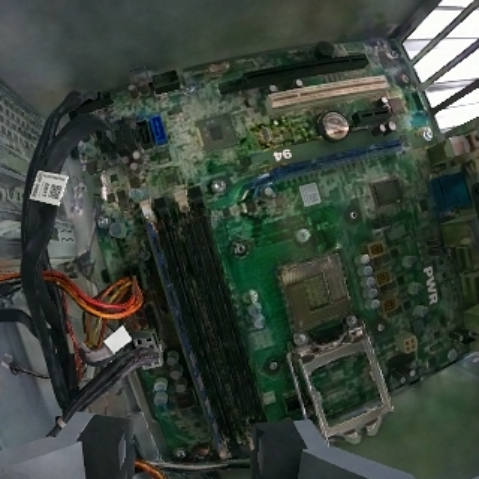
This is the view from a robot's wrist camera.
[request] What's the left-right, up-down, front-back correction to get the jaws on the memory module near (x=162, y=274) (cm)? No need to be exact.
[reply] left: 2 centimeters / up: 4 centimeters / forward: 9 centimeters
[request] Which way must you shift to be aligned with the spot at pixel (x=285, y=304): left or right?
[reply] right
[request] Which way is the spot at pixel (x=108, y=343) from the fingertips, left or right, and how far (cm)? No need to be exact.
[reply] left: 4 centimeters
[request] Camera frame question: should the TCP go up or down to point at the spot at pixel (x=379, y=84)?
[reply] up
